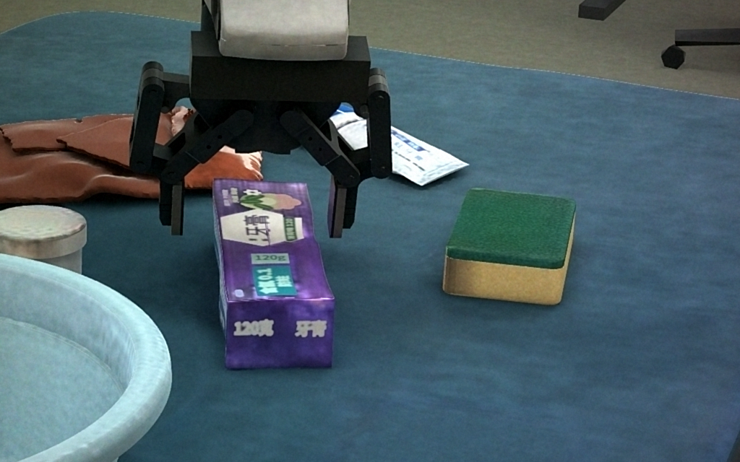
Operator: Now find how far the purple toothpaste box at pixel (275, 236) is from the surface at (416, 76). I need it in m. Format: JSON
Robot: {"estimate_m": 0.486}
Operator: Order the surface at (119, 309) and the purple toothpaste box at pixel (275, 236) by distance to the camera: which is closest? Format: JSON
Robot: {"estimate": "surface at (119, 309)"}
Operator: the depth at the surface at (242, 424)? I need it in m. Format: JSON
Robot: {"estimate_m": 0.933}
Operator: What distance separates the surface at (652, 272) from the camera? I need it in m. Format: JSON
Robot: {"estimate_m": 1.149}
Operator: Say the depth of the surface at (240, 219). I need it in m. Format: JSON
Robot: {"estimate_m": 1.087}
Operator: In three-dimensional space, how far apart are the surface at (242, 424) and the surface at (240, 219)? I need it in m. Format: JSON
Robot: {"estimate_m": 0.185}
Operator: Which is closer to the camera if you compare the surface at (416, 76) and the surface at (215, 286)? Format: JSON
Robot: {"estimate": "surface at (215, 286)"}
Operator: Measure the straight-line distance from the surface at (119, 309) to the surface at (215, 286). I need it in m. Format: JSON
Robot: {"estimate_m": 0.276}
